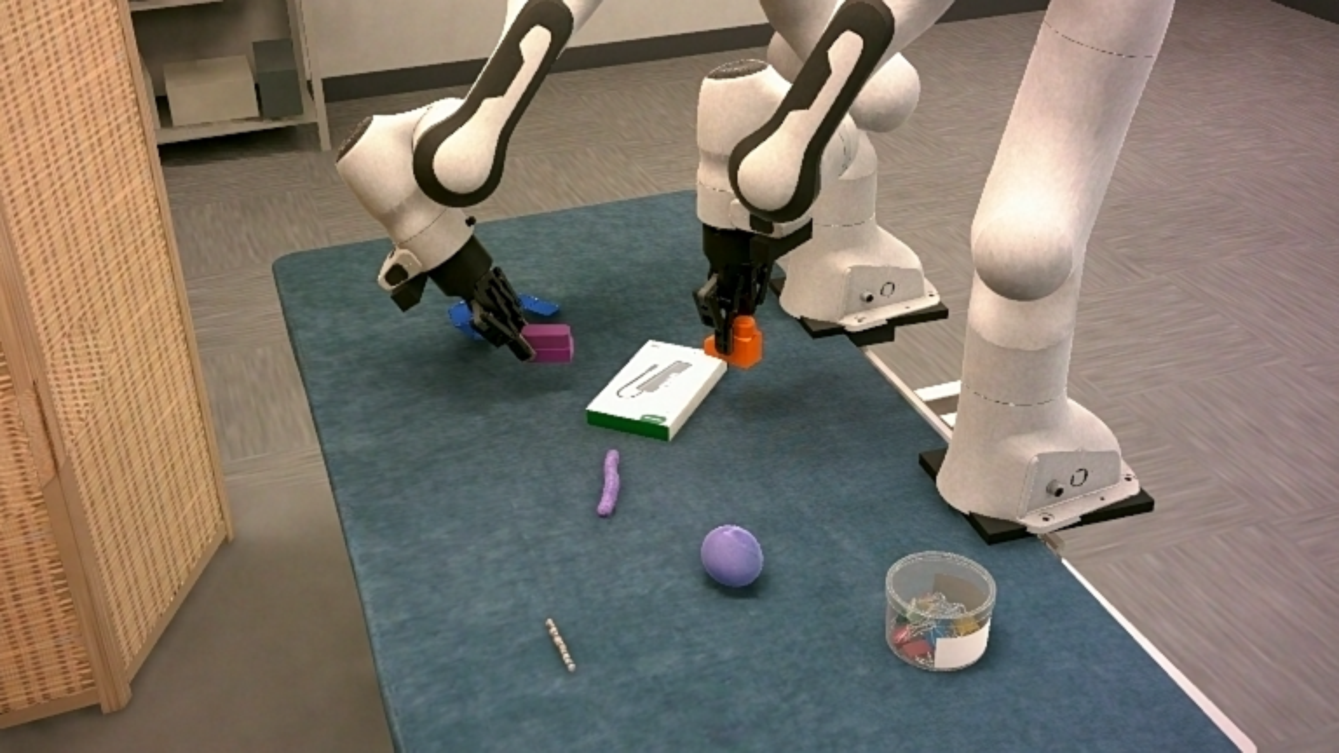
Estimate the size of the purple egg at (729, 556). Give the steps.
Actual size ≈ 6.3 cm
Edges: (700, 556), (761, 556)
Size in the image = 761 − 700 = 61 px
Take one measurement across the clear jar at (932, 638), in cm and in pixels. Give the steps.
Actual size ≈ 9.6 cm
Edges: (885, 633), (986, 644)
Size in the image = √((986 − 885)² + (644 − 633)²) = 102 px
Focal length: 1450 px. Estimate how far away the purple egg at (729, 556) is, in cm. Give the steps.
Depth = focal length × actual size ÷ size in the image = 1450 × 6.3 ÷ 61 = 149.8 cm
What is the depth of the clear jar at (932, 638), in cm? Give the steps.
Depth = focal length × actual size ÷ size in the image = 1450 × 9.6 ÷ 102 = 136.5 cm
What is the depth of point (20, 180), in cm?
207.3
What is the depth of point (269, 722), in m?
2.399
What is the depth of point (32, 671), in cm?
233.9
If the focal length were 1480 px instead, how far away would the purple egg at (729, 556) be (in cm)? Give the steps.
Depth = focal length × actual size ÷ size in the image = 1480 × 6.3 ÷ 61 = 152.9 cm
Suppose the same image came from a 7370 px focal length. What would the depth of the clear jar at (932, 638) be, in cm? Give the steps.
Depth = focal length × actual size ÷ size in the image = 7370 × 9.6 ÷ 102 = 693.6 cm
